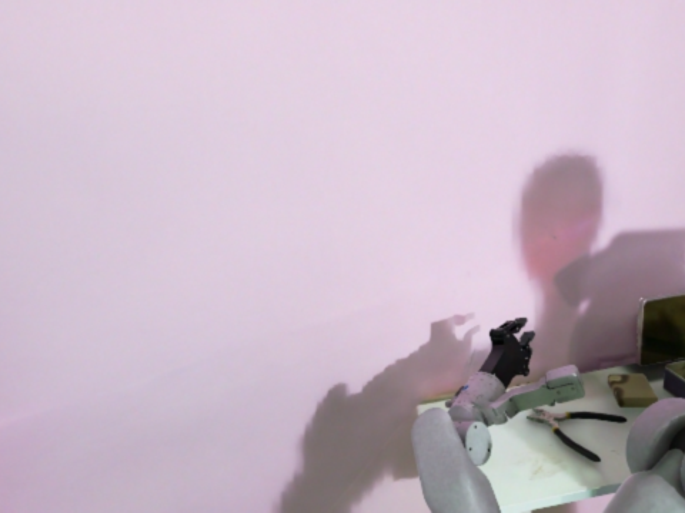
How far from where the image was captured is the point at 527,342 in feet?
3.932

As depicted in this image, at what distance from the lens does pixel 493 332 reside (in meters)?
1.160

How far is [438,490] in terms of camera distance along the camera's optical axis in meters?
0.931

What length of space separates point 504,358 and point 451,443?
0.717ft

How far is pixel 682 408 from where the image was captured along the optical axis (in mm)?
797

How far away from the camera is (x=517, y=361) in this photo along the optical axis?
1159mm

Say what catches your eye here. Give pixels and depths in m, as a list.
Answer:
- tan rectangular block [628, 396]: 1.360 m
- black handled pliers [547, 418]: 1.330 m
- rectangular tin lid [678, 319]: 1.482 m

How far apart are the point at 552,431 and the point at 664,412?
0.520m

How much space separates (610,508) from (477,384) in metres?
0.324

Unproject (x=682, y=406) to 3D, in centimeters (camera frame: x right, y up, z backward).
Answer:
(36.1, -15.9, -80.0)

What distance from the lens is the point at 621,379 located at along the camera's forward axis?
1.413 metres

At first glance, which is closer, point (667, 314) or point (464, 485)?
point (464, 485)

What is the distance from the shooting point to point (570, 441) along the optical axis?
1.265 metres

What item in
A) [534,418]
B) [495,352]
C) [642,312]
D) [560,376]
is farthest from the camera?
[642,312]

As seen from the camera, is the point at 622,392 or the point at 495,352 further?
the point at 622,392

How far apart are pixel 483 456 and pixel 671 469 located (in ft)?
0.938

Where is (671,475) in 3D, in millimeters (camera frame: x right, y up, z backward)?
(334, -221, -764)

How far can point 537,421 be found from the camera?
52.53 inches
